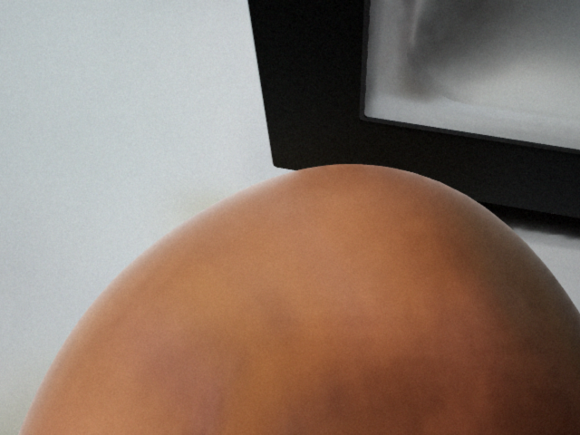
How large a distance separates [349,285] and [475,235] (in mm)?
16

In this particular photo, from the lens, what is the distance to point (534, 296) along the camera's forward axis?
0.223 feet

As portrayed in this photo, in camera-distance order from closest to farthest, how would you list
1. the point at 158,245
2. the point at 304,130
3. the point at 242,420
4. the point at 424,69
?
the point at 242,420
the point at 158,245
the point at 424,69
the point at 304,130

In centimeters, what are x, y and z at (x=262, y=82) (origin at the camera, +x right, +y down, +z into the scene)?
(-0.6, -2.9, 15.6)

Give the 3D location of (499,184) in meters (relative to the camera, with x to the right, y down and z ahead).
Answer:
(0.049, -0.008, 0.170)

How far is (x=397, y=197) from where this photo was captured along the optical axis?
0.074 meters

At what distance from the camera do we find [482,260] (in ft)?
0.224

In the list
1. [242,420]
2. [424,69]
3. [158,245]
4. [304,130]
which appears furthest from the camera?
[304,130]

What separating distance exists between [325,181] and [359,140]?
0.091 m

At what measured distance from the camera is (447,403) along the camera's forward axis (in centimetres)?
5.7

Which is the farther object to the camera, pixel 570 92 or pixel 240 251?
pixel 570 92

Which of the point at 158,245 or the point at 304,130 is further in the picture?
the point at 304,130

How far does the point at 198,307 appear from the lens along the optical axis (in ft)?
0.214

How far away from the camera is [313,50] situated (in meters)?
0.143

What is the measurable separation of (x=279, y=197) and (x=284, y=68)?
7.9 cm

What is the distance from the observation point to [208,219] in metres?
0.077

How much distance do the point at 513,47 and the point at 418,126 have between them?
2.6 cm

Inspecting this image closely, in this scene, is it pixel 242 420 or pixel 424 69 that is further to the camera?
pixel 424 69

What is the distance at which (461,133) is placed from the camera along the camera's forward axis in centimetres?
15.5

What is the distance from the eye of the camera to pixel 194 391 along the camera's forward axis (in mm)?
60

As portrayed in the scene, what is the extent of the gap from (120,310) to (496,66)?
10.8 cm

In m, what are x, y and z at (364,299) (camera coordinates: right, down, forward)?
(0.006, 0.007, 0.063)

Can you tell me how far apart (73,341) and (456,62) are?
0.105 m
